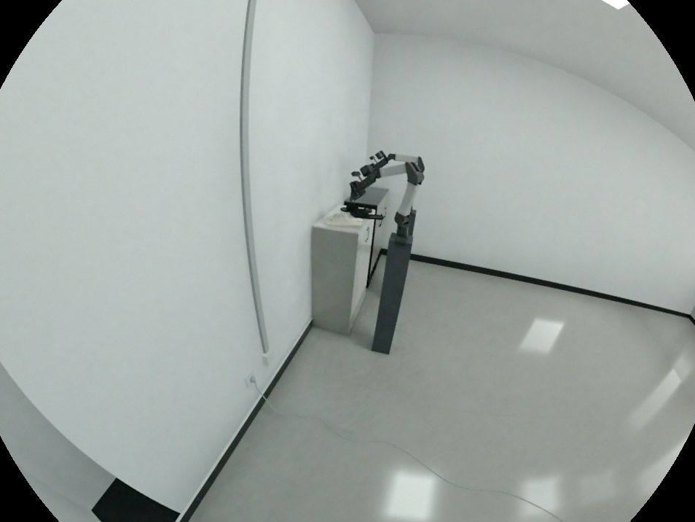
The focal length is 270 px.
[request] From the camera, how far is the white cabinet at pixel (346, 256)?
[reply] 180 centimeters
[request] What's the distance to the surface at (91, 407) from the camera position?
[reply] 39 centimeters
[request] Say which is more distant from the camera: the surface at (92, 303) or the surface at (378, 265).
[reply] The surface at (378, 265)
[request] How far into the scene is the surface at (422, 448), counting from the camera?
[reply] 123 centimeters
[request] What's the camera depth reading for the surface at (170, 348)?
[reply] 72 centimeters
[request] At what distance from the camera does the surface at (307, 75) appear?
[reply] 124 centimeters
[request] i need the depth for the surface at (388, 307)
[reply] 174 centimeters
